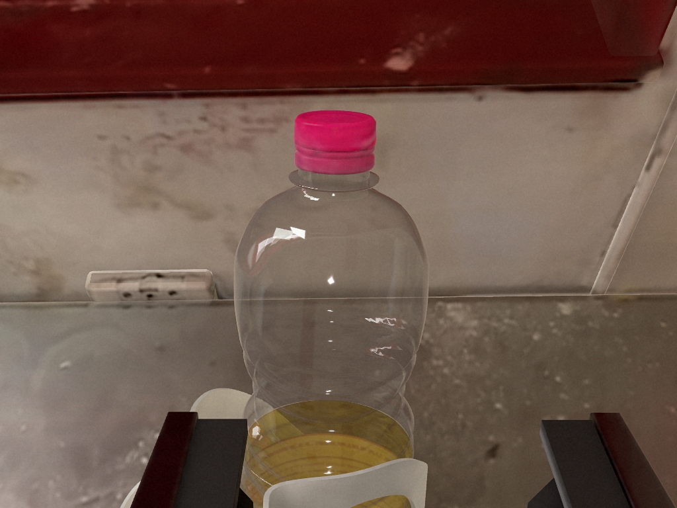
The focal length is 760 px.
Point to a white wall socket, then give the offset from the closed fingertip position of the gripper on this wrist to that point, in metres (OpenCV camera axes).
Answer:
[123, 290], offset (-0.147, -0.009, 0.371)

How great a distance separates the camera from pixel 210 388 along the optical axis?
1.516 feet

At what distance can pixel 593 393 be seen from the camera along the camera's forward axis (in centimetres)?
46.3

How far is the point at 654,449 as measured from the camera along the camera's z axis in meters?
0.442

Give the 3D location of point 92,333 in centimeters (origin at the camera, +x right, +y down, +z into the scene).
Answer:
(-15.7, 5.0, 48.4)

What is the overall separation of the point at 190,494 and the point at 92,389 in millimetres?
385

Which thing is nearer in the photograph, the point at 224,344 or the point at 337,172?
the point at 337,172

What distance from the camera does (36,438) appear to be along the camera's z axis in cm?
44.2

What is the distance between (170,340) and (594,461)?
15.84 inches

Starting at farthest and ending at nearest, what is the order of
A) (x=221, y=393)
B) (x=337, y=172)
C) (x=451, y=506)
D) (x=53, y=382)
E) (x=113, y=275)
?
(x=113, y=275)
(x=53, y=382)
(x=451, y=506)
(x=221, y=393)
(x=337, y=172)

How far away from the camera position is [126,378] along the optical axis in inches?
18.32

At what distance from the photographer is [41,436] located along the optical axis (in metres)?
0.442

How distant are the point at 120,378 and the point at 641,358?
1.062 feet

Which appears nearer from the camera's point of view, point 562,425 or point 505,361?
point 562,425

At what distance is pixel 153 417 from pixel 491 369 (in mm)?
207

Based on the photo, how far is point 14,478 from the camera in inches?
16.83

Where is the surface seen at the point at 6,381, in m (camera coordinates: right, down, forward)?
(-0.202, 0.078, 0.463)

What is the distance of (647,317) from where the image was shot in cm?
49.6
